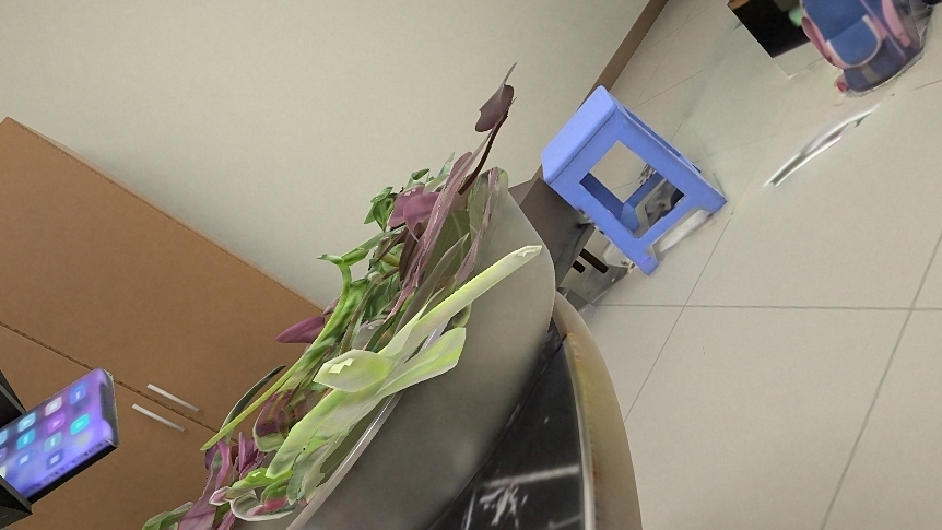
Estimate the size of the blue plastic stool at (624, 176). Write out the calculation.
True size ≈ 46.5 cm
Endpoints: (566, 123), (675, 223)
Size in the image = sqrt((675 - 566)^2 + (223 - 123)^2) = 148 px
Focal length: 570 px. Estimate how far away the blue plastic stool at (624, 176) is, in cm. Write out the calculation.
Depth = focal length * true size / size in the image = 570 * 46.5 / 148 = 179.1 cm
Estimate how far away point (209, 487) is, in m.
0.40
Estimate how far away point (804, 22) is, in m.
1.51
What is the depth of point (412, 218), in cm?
20.5
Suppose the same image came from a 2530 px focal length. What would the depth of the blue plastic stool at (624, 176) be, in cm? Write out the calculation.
Depth = focal length * true size / size in the image = 2530 * 46.5 / 148 = 794.9 cm
